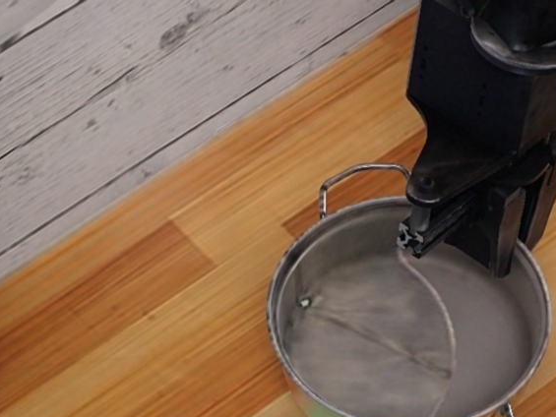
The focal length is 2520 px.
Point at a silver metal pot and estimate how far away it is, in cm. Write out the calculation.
Pixel: (361, 370)
Edge pixels: (284, 254), (526, 388)
Size in pixels = √((526 - 284)² + (388 - 254)²) = 277 px
True size ≈ 9.8 cm
Depth = focal length × true size / size in pixels = 2520 × 9.8 / 277 = 89.2 cm
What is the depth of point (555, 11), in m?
0.788
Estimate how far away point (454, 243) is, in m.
0.887
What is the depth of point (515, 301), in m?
0.891
